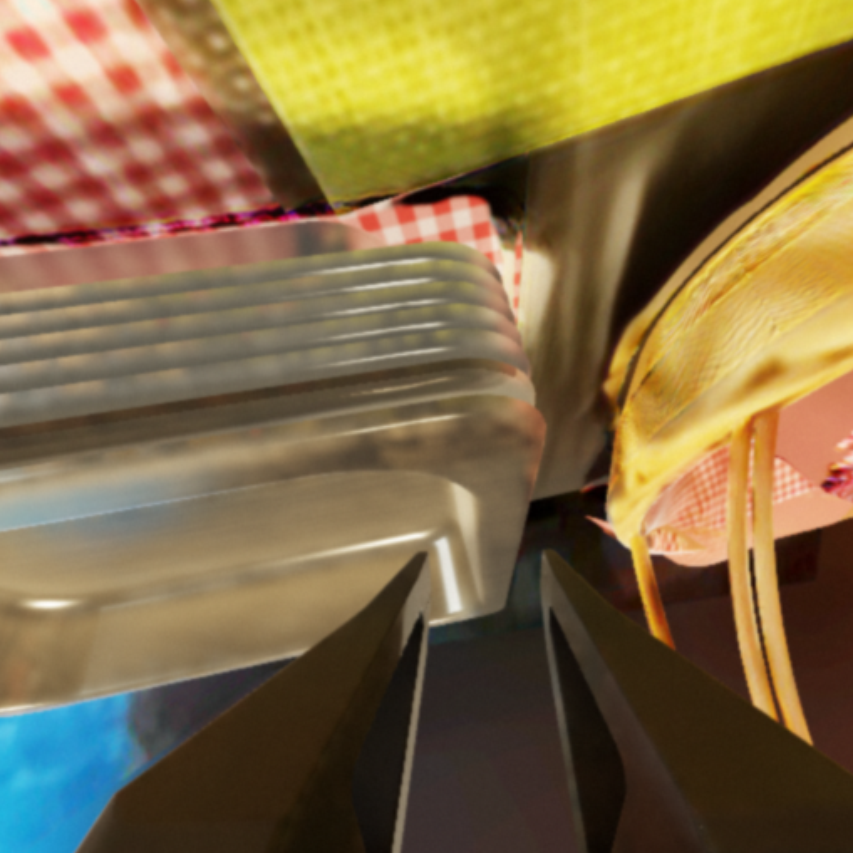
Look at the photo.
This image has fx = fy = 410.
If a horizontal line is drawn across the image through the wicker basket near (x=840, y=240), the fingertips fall below it.
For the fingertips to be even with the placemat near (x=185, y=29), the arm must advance 3.8 centimetres.
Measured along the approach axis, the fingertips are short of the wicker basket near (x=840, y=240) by 4.3 centimetres.
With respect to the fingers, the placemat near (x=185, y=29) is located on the left.
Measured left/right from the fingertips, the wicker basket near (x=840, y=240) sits 10.4 centimetres to the right.
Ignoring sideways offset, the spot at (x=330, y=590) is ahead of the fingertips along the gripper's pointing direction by 13.0 centimetres.
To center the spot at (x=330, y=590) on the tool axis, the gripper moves 10.8 centimetres to the left and 13.8 centimetres down.
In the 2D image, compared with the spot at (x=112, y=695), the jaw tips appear higher.
